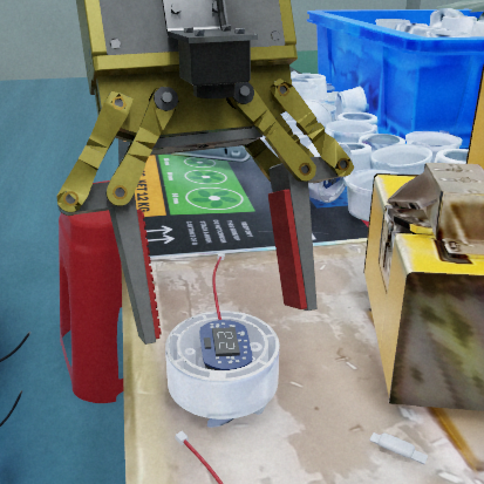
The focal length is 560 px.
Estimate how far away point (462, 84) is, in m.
0.60
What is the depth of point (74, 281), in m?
1.22
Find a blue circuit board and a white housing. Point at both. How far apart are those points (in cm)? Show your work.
Blue circuit board: at (236, 352), depth ≈ 25.6 cm
White housing: at (200, 384), depth ≈ 24.3 cm
Gap across the image ≈ 1.9 cm
Depth gap = 25.6 - 24.3 = 1.3 cm
Total distance = √(gap across the image² + depth gap²) = √(1.9² + 1.3²) = 2.3 cm
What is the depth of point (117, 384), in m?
1.29
